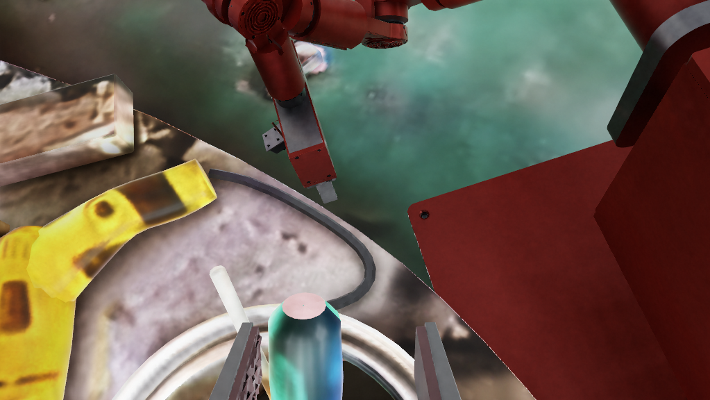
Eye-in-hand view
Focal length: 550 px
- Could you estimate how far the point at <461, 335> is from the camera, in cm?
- 37 centimeters
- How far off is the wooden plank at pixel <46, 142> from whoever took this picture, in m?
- 0.45 meters
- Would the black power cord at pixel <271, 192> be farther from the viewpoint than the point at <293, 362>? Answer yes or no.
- yes
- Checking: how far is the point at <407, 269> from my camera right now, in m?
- 0.39 meters
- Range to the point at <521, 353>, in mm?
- 605 millimeters
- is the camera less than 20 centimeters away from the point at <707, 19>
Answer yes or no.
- no
